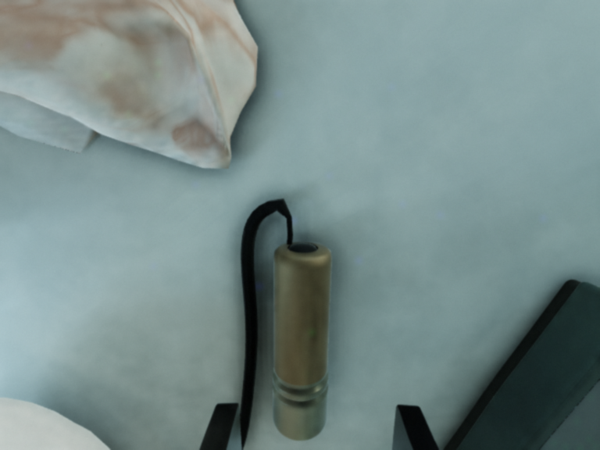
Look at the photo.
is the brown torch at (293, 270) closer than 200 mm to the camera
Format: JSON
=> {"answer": true}
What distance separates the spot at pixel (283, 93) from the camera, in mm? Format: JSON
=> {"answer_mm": 116}
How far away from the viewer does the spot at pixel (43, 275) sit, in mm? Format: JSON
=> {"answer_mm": 135}
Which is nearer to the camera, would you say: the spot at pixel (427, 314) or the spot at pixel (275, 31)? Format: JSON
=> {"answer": "spot at pixel (275, 31)"}
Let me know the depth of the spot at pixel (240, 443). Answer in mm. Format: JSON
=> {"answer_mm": 88}
